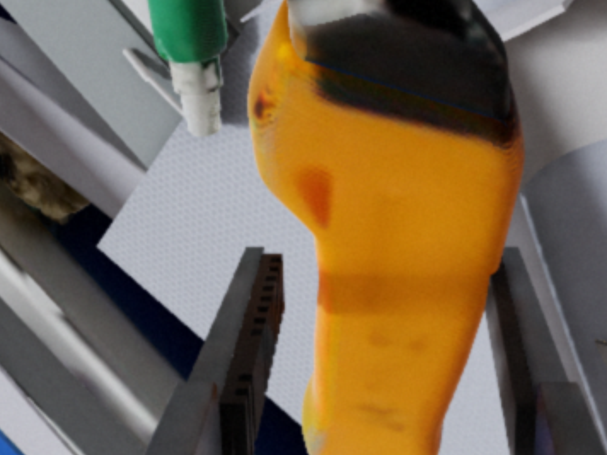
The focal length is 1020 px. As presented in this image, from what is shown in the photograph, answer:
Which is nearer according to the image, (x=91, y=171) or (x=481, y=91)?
(x=481, y=91)

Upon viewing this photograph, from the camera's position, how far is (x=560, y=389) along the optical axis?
0.471ft

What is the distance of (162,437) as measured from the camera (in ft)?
0.45

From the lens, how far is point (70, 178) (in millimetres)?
635

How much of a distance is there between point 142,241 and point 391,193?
1.202 feet

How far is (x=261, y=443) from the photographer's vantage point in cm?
72.1

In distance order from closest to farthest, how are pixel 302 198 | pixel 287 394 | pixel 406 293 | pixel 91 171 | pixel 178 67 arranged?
1. pixel 302 198
2. pixel 406 293
3. pixel 178 67
4. pixel 287 394
5. pixel 91 171

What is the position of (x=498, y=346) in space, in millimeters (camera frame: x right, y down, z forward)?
(33, 20, 172)

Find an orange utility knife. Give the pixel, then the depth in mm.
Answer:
(413,321), 199 mm

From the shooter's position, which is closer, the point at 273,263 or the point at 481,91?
the point at 481,91

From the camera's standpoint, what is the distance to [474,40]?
14.8 centimetres

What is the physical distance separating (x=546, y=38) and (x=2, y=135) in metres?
0.40

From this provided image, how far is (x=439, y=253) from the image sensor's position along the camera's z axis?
182 millimetres

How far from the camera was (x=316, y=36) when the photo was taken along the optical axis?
0.15 meters

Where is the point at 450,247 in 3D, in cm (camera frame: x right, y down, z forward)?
(2.6, 0.4, 18.1)

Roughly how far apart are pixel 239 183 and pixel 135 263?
0.292 ft

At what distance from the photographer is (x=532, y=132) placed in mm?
393

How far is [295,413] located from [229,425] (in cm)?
38.9
